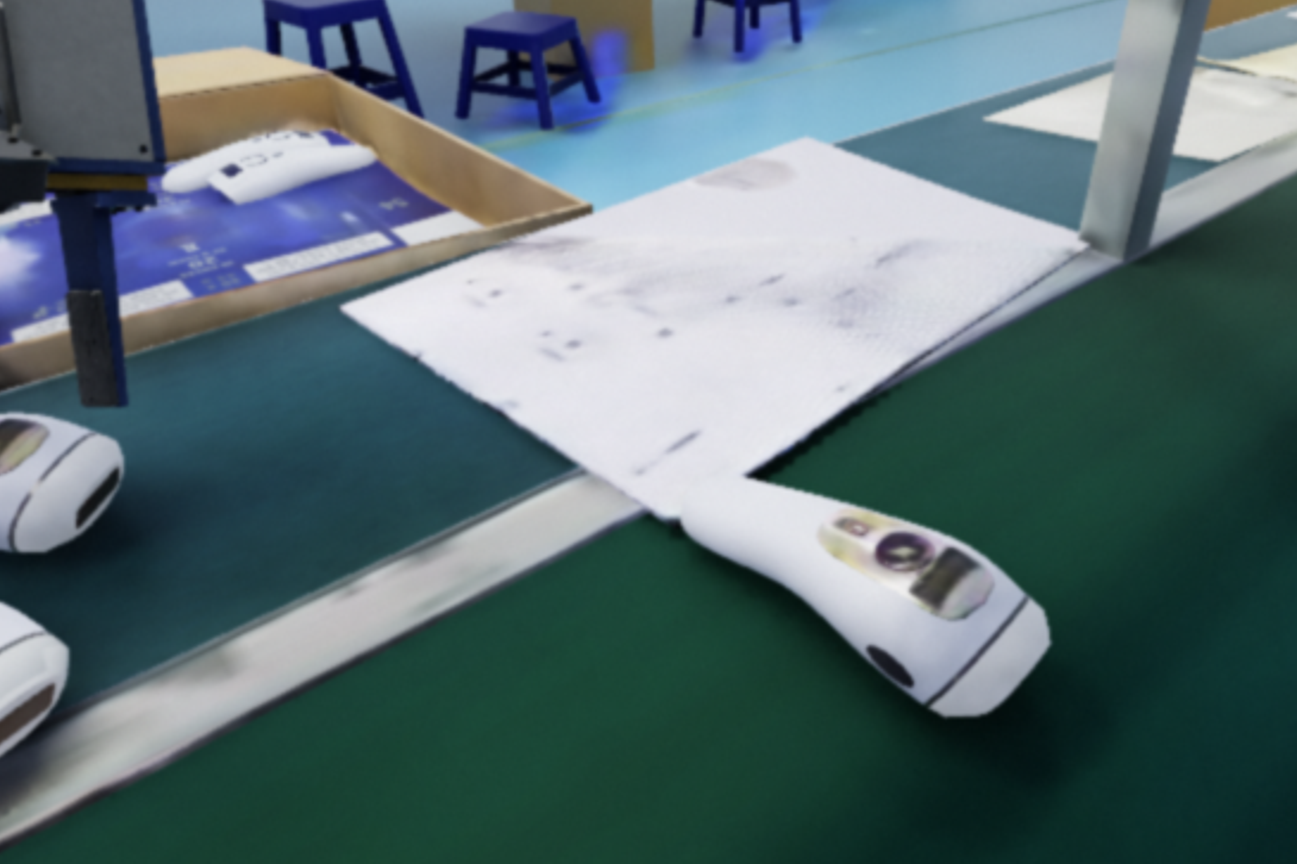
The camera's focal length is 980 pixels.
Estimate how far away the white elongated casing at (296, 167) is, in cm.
103.5
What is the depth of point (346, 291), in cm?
71.8
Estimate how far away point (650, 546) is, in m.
0.495
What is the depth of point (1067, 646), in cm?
44.3
